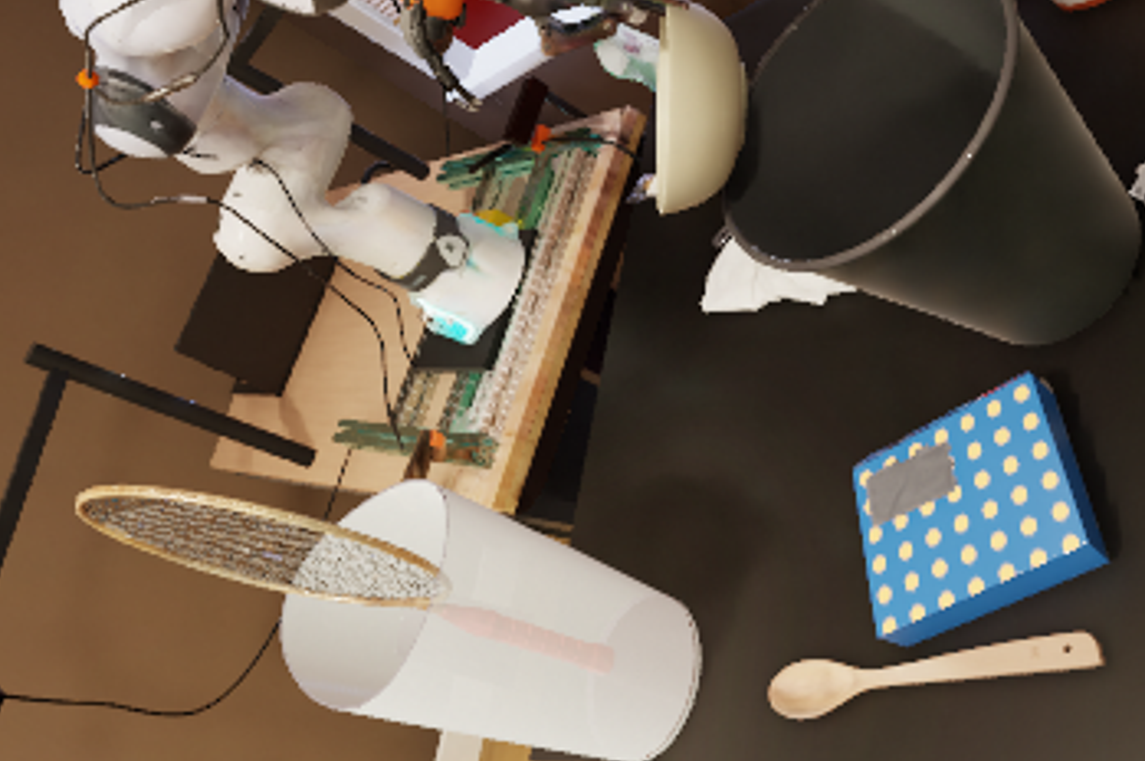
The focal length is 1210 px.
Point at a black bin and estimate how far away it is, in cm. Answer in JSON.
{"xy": [851, 172], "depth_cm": 106.6}
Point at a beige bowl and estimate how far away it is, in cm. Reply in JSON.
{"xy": [707, 139], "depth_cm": 85.3}
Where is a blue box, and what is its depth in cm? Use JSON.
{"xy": [1031, 526], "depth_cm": 90.7}
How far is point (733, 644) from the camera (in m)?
1.128
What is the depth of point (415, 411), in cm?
178.9
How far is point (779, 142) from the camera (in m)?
1.034
